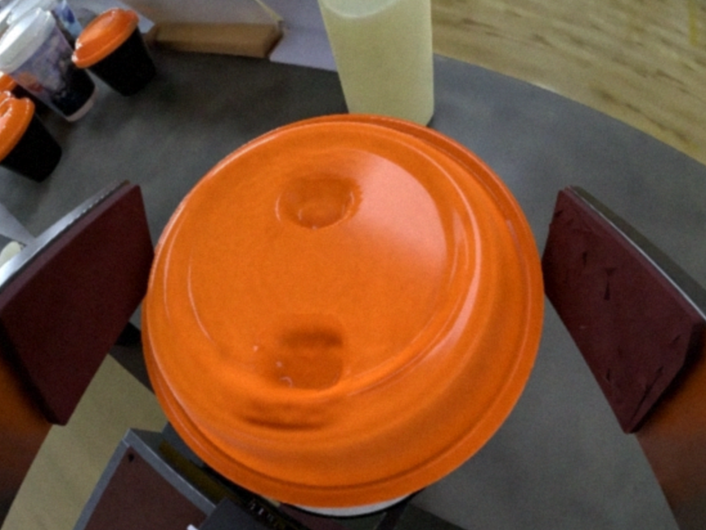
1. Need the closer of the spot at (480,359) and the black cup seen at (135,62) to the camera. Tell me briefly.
The nearer one is the spot at (480,359).
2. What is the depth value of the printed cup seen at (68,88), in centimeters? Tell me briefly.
I'd say 39.0 centimeters.
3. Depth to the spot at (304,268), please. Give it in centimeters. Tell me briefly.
Close to 7.4 centimeters.
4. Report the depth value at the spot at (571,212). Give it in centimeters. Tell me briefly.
The camera is 6.8 centimeters from the spot at (571,212).
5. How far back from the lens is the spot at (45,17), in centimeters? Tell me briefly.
Close to 32.0 centimeters.
